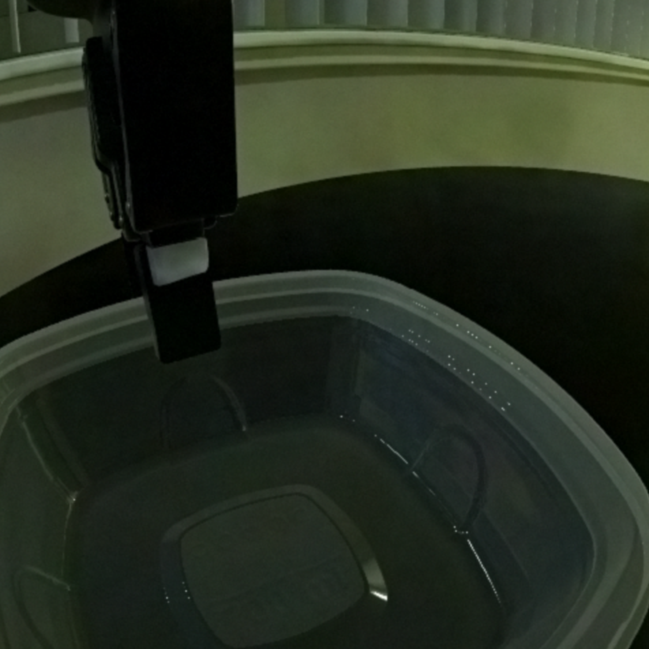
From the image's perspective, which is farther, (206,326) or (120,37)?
(206,326)

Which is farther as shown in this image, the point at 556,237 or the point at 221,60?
the point at 556,237

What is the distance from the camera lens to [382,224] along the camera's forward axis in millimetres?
390

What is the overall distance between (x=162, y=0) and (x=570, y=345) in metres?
0.24

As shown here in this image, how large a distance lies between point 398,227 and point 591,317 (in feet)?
0.52

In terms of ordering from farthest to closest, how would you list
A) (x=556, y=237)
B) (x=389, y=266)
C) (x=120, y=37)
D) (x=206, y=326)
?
(x=556, y=237)
(x=389, y=266)
(x=206, y=326)
(x=120, y=37)

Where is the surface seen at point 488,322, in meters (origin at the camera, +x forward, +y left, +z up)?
(0.278, -0.088, 0.001)

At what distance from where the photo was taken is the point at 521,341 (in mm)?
263

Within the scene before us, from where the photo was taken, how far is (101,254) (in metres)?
0.34

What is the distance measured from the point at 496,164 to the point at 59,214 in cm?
79.2

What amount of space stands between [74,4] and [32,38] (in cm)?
59.6

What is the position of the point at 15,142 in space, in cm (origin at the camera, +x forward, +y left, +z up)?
(54.6, 37.5, 21.8)

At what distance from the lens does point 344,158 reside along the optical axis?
0.80 meters

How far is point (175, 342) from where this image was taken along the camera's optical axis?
6.25 inches

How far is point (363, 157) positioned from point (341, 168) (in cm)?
4.3

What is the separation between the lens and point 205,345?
0.16 metres

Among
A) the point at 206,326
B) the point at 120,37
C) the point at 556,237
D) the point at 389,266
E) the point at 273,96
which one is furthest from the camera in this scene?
the point at 273,96

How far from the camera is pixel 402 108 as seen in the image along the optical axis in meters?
0.81

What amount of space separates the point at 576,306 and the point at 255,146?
546 mm

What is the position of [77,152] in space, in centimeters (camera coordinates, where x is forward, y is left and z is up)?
(59.4, 31.0, 21.4)

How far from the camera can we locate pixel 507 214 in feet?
1.37

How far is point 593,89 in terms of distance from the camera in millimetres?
1031
